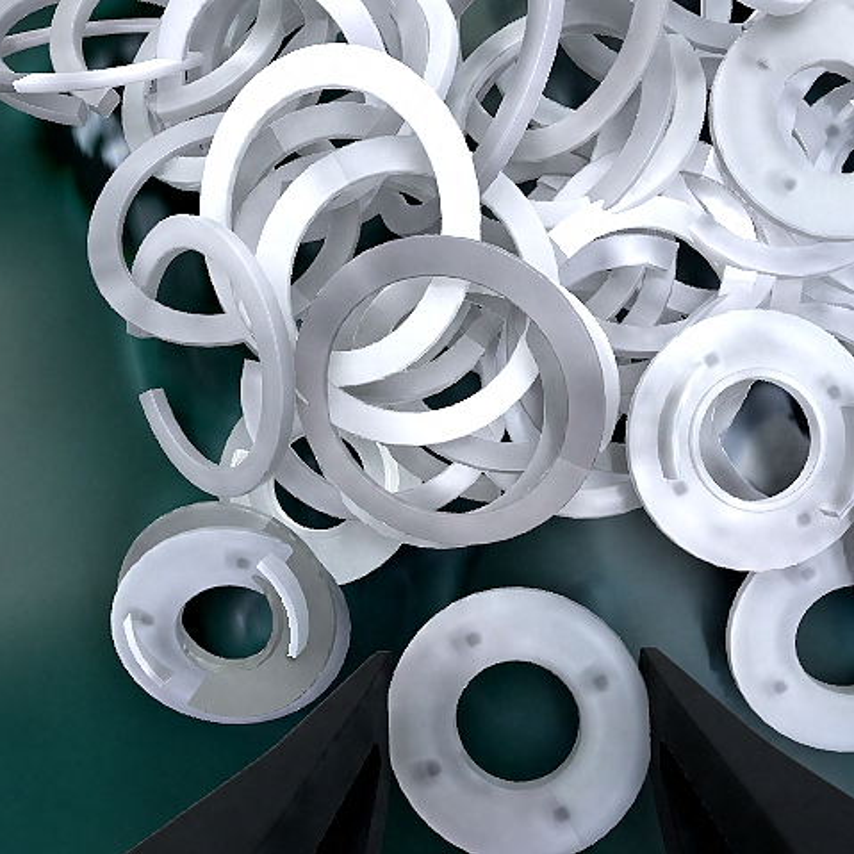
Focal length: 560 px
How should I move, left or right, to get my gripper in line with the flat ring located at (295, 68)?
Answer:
left
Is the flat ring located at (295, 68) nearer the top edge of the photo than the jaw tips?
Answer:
yes
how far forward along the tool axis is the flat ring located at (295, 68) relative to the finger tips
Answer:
0.017 m
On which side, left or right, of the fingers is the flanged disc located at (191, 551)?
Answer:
left
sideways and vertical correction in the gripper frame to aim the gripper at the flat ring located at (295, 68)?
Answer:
left: 0.035 m, up: 0.101 m
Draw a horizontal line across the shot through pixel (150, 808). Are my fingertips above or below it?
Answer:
above
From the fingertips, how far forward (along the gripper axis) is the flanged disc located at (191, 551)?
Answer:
0.009 m
